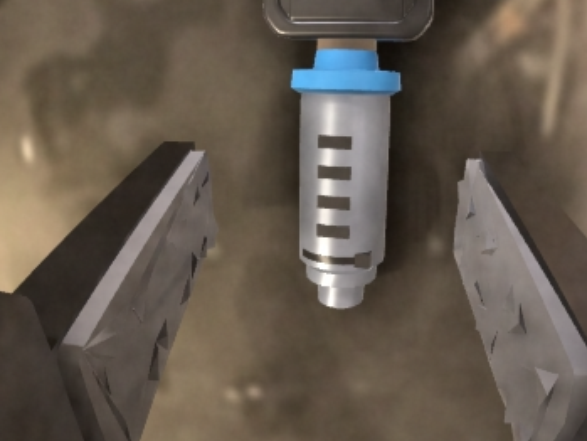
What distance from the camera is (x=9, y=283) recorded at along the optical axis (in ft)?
0.298

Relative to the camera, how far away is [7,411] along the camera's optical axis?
27 mm

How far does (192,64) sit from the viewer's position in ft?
0.255

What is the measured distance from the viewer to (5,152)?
0.278ft

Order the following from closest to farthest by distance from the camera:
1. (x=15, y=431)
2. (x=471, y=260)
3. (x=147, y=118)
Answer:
(x=15, y=431), (x=471, y=260), (x=147, y=118)

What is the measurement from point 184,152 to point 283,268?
2.9 centimetres

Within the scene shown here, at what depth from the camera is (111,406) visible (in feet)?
0.124

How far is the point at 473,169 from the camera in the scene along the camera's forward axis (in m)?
0.061

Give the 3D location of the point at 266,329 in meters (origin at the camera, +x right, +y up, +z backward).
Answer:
(-0.005, -0.019, -0.086)

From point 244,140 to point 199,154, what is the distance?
1.6 centimetres

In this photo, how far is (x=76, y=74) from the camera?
0.262 ft

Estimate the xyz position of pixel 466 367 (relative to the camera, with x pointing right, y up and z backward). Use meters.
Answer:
(0.030, -0.027, -0.085)

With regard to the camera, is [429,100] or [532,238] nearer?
[532,238]

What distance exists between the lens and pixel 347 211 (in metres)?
0.067

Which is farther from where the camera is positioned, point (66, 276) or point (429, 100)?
point (429, 100)

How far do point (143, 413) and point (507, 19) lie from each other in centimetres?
7.4

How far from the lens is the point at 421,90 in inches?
2.95

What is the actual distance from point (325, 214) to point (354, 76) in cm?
1.9

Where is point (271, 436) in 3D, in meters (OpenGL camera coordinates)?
(-0.005, -0.042, -0.092)

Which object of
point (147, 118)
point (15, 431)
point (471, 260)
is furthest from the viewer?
point (147, 118)

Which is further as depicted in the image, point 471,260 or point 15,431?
point 471,260
